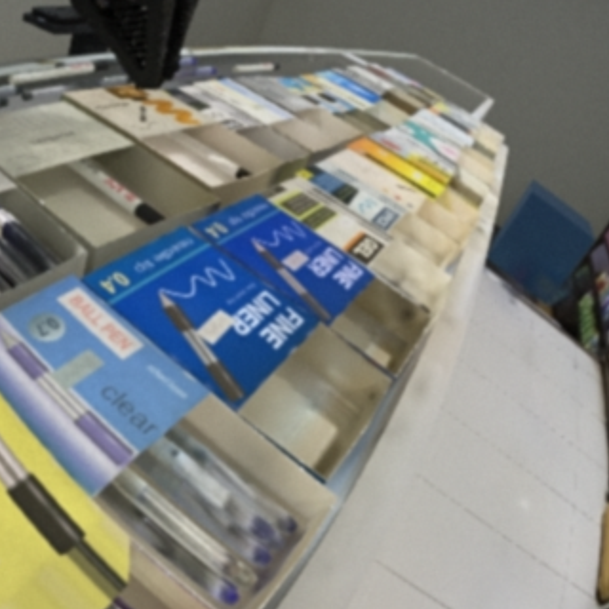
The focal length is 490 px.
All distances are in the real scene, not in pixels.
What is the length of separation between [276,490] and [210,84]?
0.42 m

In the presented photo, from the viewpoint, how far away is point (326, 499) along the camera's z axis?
0.19m

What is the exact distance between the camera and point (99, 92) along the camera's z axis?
0.34m

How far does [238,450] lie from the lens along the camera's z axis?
0.651 ft

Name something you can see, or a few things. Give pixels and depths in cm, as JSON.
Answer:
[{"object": "blue pen display box", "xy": [330, 394], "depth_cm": 25.7}, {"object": "white pen display box", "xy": [128, 118], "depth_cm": 31.9}]

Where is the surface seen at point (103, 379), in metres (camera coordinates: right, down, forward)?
(-0.075, 0.029, 0.171)

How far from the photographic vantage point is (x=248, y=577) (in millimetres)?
156

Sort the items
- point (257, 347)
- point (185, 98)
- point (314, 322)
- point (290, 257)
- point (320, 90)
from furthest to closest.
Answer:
point (320, 90) > point (185, 98) > point (290, 257) > point (314, 322) > point (257, 347)

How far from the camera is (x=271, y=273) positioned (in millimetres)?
264

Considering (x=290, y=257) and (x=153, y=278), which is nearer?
(x=153, y=278)

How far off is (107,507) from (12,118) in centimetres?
26.0

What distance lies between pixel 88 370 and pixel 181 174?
0.546ft

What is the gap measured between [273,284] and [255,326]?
0.04 metres

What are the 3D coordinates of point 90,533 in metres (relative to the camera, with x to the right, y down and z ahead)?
(-0.063, 0.073, 0.130)

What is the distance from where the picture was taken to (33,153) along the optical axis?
246mm

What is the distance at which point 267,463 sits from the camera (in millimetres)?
193

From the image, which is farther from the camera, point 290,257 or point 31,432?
point 290,257

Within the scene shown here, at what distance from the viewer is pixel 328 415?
24.5 centimetres
